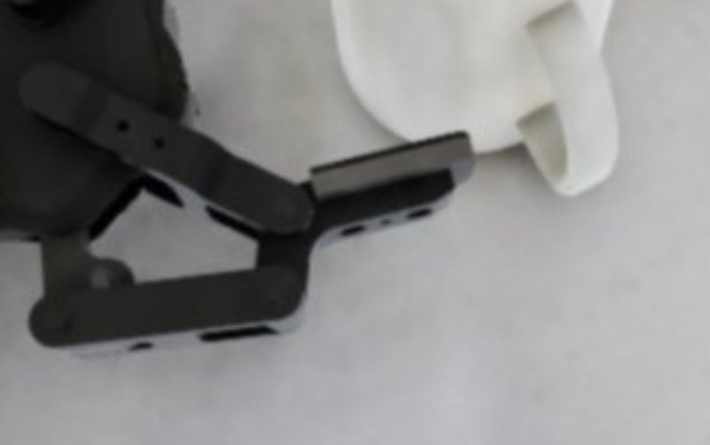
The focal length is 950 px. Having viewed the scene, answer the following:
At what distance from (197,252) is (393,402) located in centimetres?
7.2

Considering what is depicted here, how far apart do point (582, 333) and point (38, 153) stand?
0.149 metres

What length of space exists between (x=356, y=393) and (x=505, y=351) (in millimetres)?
43

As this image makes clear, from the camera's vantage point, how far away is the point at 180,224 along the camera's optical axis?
0.279 m

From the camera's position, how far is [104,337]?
0.202 metres

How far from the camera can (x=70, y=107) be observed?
8.15 inches

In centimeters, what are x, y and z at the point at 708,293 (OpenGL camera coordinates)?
(9.6, -2.0, -26.0)

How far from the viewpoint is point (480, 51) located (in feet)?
0.705

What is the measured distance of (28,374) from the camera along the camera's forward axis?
0.273m

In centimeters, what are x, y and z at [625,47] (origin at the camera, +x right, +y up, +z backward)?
(7.7, 5.0, -27.8)

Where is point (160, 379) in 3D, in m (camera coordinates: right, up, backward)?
(-0.056, -0.045, -0.269)

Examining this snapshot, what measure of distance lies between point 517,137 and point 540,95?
2.4 cm

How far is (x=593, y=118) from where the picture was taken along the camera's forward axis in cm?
21.3

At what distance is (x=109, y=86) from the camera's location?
217 millimetres

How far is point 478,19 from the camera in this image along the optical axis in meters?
0.201

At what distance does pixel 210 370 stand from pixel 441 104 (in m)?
0.098

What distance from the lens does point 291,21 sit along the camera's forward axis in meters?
0.290
